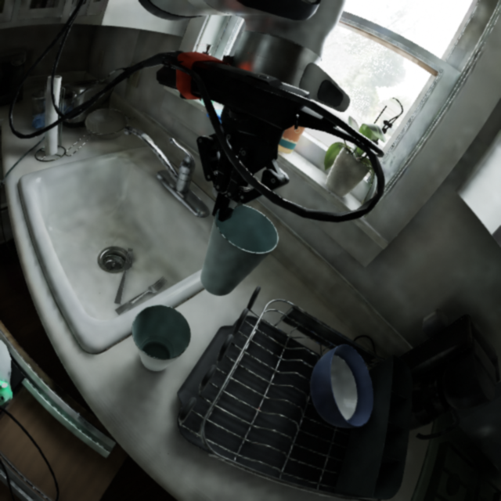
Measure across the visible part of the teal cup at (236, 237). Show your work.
Physical size ≈ 13.0 cm
Edge pixels: (200, 275), (261, 213)
Apparent size = √((261 − 200)² + (275 − 213)²) = 87 px
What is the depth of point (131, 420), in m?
0.316
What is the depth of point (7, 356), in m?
0.281
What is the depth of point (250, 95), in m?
0.142
